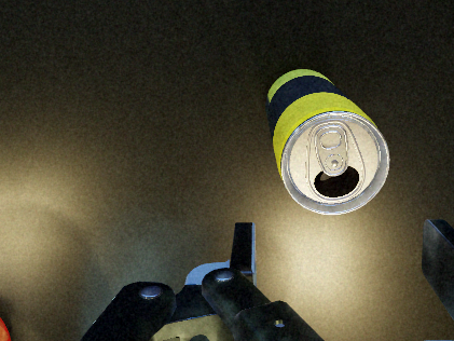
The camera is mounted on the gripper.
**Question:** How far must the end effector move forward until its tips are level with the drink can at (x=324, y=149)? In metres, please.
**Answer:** about 0.058 metres

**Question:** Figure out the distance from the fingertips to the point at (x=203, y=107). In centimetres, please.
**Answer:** about 20.8 centimetres

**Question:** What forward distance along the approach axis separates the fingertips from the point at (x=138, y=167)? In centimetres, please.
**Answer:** about 19.7 centimetres

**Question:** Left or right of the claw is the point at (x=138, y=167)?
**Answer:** left

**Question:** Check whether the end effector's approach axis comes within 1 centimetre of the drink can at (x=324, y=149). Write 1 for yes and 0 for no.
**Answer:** 0

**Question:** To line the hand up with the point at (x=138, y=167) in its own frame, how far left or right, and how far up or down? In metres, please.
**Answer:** left: 0.126 metres / down: 0.027 metres

